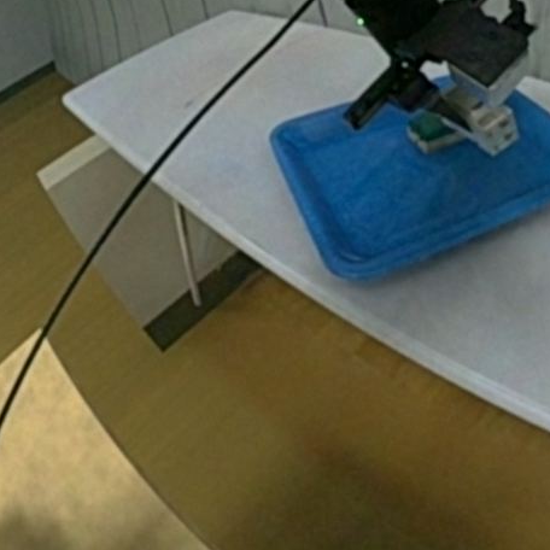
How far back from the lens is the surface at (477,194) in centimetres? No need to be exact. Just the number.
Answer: 41
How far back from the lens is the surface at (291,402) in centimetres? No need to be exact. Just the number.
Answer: 110
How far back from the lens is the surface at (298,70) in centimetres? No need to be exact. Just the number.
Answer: 67
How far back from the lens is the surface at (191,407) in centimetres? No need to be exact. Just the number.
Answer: 115
